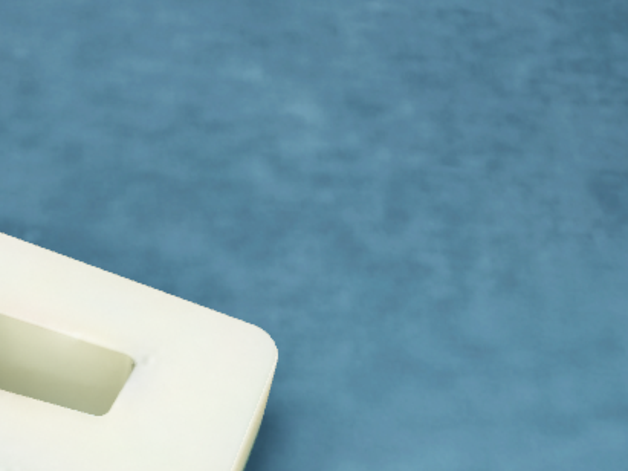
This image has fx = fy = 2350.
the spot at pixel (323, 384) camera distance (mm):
621
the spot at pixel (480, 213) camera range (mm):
673
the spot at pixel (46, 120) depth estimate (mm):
668
